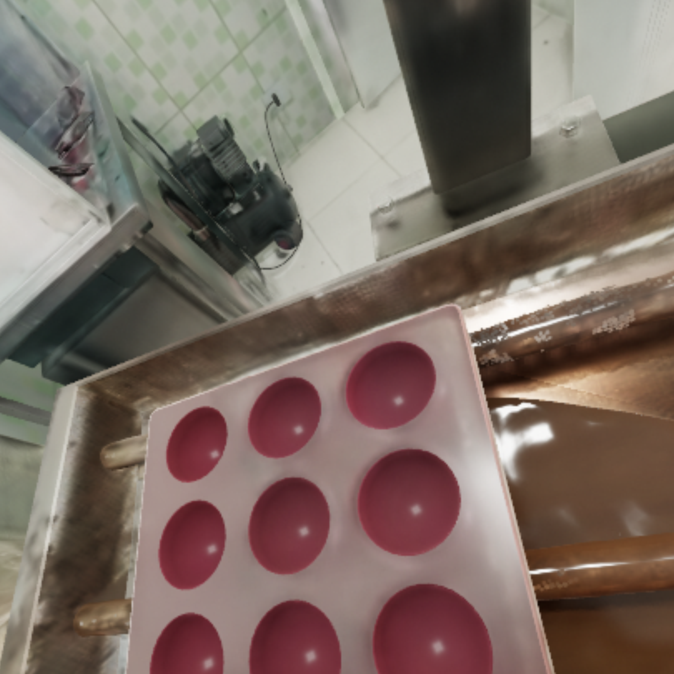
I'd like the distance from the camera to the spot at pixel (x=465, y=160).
28.5 cm
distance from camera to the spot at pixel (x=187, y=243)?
141.4 cm
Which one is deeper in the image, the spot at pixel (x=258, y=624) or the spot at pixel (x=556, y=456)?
the spot at pixel (x=556, y=456)
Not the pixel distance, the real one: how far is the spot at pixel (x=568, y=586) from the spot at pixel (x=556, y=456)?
5.7 cm
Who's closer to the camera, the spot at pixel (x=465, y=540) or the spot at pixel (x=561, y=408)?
the spot at pixel (x=465, y=540)
